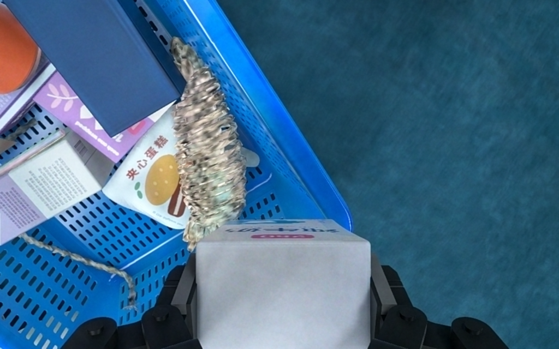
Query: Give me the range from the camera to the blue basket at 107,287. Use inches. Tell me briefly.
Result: The camera is separated from the blue basket at 107,287 by 15.9 inches.
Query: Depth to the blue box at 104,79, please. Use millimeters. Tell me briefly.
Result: Seen from the camera, the blue box at 104,79 lies at a depth of 256 millimeters.
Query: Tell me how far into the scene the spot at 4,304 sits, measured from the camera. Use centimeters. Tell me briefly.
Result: The estimated depth of the spot at 4,304 from the camera is 31.9 centimeters.
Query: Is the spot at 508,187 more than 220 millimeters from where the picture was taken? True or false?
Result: True
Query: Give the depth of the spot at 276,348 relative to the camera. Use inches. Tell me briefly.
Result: Relative to the camera, the spot at 276,348 sits at a depth of 6.1 inches.
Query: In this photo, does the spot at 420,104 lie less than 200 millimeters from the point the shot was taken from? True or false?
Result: False
